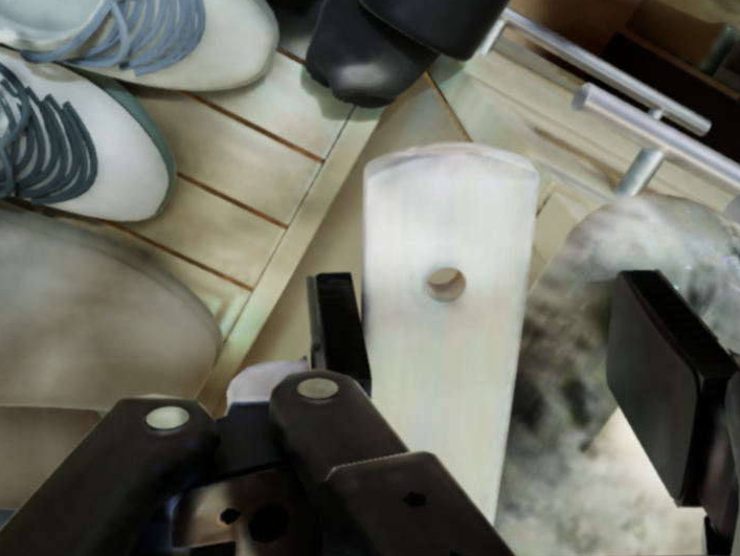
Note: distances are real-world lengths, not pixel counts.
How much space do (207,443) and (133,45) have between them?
41.0 cm

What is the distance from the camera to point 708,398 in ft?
0.449

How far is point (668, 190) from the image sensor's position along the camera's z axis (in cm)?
50.0

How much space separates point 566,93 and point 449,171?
59.1cm

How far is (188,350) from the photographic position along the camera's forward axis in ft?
1.830

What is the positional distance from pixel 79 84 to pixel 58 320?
125 millimetres

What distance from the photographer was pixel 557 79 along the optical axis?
789mm

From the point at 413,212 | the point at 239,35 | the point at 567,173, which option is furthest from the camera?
the point at 239,35

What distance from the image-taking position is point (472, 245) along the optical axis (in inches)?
6.14

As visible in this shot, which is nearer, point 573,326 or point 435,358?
point 435,358

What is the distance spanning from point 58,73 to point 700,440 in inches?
17.77

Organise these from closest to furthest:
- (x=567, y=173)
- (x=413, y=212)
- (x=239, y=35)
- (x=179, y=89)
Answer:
1. (x=413, y=212)
2. (x=567, y=173)
3. (x=239, y=35)
4. (x=179, y=89)

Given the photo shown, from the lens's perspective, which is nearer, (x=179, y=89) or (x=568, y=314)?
(x=568, y=314)

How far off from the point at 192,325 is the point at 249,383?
1.474 feet

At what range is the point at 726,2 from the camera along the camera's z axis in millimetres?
1018

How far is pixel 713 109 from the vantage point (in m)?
0.760

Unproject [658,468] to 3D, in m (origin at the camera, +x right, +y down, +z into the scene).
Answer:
(0.042, 0.028, 0.152)

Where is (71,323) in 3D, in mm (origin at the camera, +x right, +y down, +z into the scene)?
(-154, 23, 513)

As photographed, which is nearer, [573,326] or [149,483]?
[149,483]

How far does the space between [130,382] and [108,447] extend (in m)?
0.431

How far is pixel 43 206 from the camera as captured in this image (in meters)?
0.579

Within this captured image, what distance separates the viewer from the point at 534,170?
153 millimetres

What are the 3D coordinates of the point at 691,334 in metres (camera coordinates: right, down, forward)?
(0.046, 0.008, 0.146)
